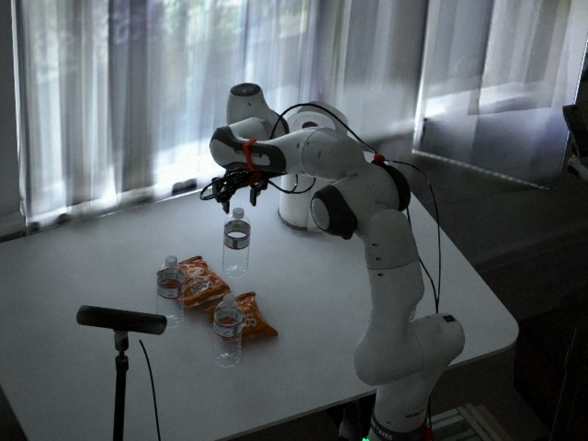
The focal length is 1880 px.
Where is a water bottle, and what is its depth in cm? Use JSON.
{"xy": [237, 251], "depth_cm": 450.4}
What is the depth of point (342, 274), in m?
4.606
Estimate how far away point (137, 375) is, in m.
4.304
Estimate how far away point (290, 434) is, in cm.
520.2
